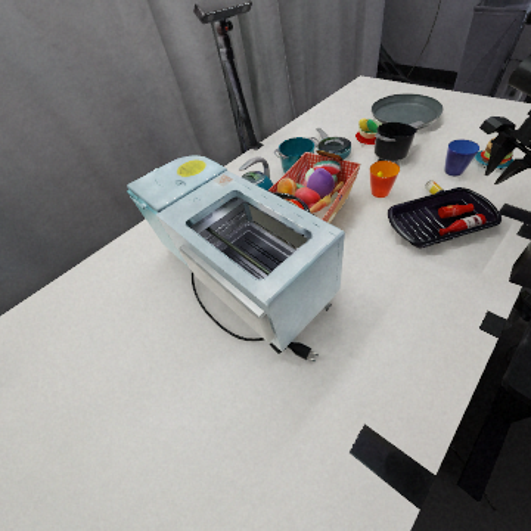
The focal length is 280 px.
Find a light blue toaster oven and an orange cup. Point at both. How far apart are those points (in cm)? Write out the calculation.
Light blue toaster oven: pixel (198, 193), depth ≈ 56.0 cm
Orange cup: pixel (381, 183), depth ≈ 74.0 cm
Difference across the image ≈ 44.0 cm
Depth difference = 74.0 - 56.0 = 18.0 cm
Total distance = √(difference across the image² + depth difference²) = √(44.0² + 18.0²) = 47.5 cm
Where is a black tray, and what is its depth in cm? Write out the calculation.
Location: (424, 217)
Edge pixels: (395, 230), (491, 202)
Size in pixels = √((491 - 395)² + (230 - 202)²) = 100 px
Real size ≈ 25.8 cm
Depth = focal length × real size / size in pixels = 280 × 25.8 / 100 = 72.2 cm
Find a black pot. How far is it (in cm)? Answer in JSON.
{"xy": [397, 139], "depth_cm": 81.5}
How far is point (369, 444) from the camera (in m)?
0.439
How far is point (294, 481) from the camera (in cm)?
42.1
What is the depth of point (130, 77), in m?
1.067
